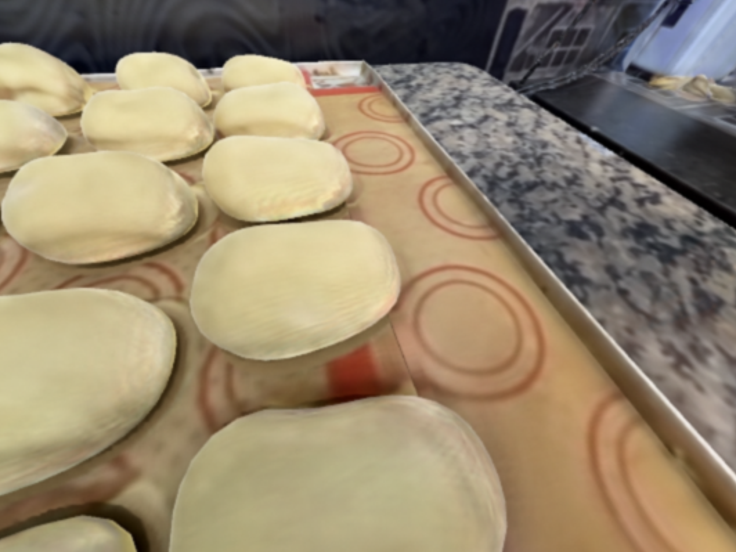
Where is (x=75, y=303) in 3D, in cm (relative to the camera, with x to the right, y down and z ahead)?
(-6.9, 0.6, 6.6)

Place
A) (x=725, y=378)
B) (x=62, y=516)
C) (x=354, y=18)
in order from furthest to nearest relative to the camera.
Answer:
(x=354, y=18)
(x=725, y=378)
(x=62, y=516)

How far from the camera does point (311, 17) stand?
8.99 inches

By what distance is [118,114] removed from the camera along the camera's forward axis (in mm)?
121

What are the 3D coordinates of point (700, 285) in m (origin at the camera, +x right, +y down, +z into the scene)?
(0.135, 0.003, 0.106)

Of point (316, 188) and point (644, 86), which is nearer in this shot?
point (316, 188)

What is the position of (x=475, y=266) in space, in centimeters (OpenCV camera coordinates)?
(4.2, -0.5, 10.3)

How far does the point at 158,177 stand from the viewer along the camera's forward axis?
3.87 inches

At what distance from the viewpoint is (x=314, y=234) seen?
74 millimetres

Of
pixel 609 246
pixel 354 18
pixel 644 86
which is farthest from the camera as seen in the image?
pixel 644 86

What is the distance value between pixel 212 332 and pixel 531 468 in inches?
3.27

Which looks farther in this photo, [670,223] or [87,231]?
[670,223]

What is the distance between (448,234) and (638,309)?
7.4cm

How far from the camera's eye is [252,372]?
0.08 meters

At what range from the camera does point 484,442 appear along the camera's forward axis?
71 mm

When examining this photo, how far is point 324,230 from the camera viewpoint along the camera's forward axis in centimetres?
7.6

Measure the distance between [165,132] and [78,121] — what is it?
0.09 m

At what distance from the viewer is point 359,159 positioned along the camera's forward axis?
14.4 cm

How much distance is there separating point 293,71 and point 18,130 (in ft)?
0.46

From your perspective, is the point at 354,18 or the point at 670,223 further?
the point at 354,18

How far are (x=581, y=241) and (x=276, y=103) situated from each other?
158 mm

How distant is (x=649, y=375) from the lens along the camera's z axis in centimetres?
8.6

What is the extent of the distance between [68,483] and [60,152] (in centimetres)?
16.5
